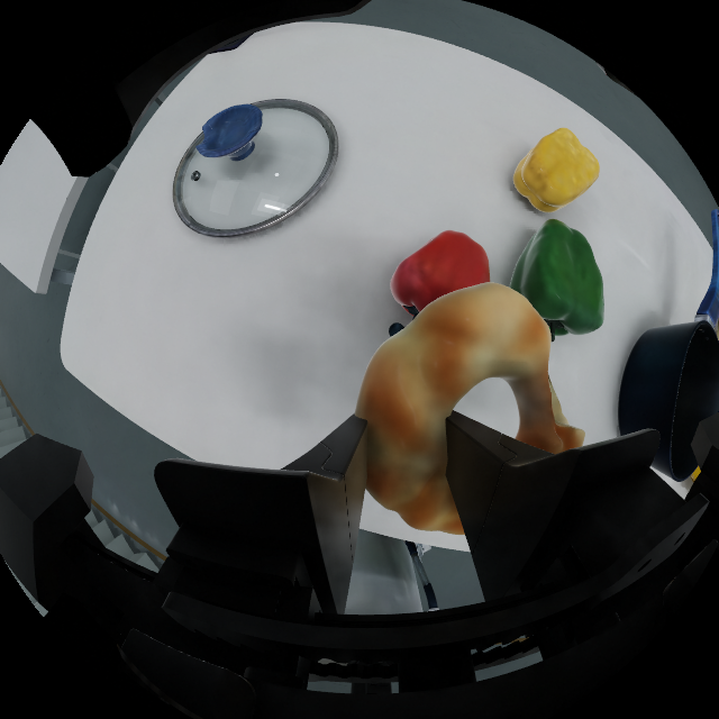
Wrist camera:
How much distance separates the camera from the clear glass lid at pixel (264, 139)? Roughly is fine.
19 centimetres
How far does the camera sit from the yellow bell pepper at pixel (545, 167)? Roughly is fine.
16 centimetres
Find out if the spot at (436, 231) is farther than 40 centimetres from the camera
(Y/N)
N
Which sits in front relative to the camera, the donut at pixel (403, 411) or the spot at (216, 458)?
the donut at pixel (403, 411)
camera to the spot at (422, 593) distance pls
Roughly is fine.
102 centimetres
